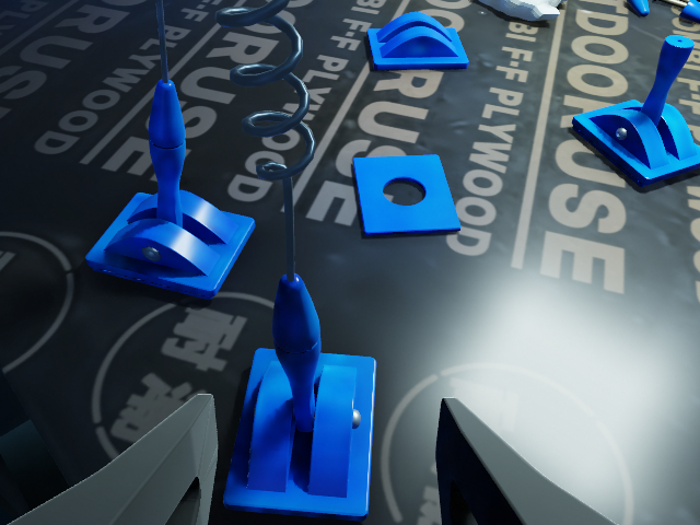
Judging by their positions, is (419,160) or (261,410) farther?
(419,160)

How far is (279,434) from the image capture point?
14.8cm

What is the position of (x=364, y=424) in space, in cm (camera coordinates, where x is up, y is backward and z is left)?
(-4.2, -16.0, -0.4)

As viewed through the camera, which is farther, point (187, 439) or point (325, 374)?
point (325, 374)

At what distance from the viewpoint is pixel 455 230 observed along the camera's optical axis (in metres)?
0.216

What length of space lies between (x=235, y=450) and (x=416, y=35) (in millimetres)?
206

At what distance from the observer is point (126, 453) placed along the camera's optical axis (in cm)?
8.5

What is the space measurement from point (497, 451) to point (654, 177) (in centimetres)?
18.2

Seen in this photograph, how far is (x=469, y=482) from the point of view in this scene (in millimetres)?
90

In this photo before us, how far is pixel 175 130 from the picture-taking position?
169 millimetres

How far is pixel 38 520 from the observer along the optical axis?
6.7cm

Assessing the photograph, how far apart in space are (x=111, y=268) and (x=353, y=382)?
0.089 metres

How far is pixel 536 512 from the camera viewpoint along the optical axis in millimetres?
71

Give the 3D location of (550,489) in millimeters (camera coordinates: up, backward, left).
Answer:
(-28, -77, -25)

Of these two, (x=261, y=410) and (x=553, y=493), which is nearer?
(x=553, y=493)

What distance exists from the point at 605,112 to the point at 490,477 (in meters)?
0.221

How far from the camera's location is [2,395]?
973 millimetres
